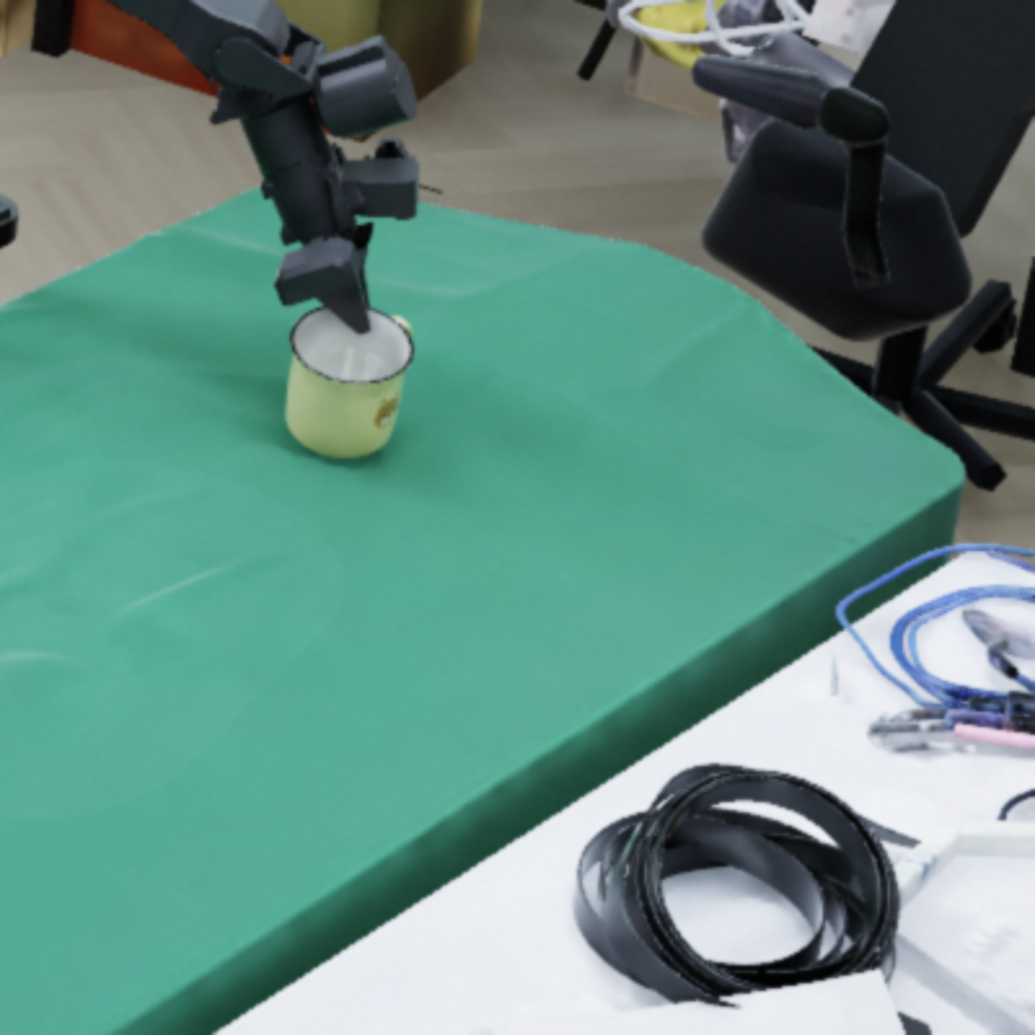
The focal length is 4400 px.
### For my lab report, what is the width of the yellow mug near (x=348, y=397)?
A grasp on the yellow mug near (x=348, y=397) requires a jaw opening of about 0.09 m.

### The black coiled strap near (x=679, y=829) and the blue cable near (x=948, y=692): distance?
In the real scene, the black coiled strap near (x=679, y=829) and the blue cable near (x=948, y=692) are separated by 0.33 m, point to point.

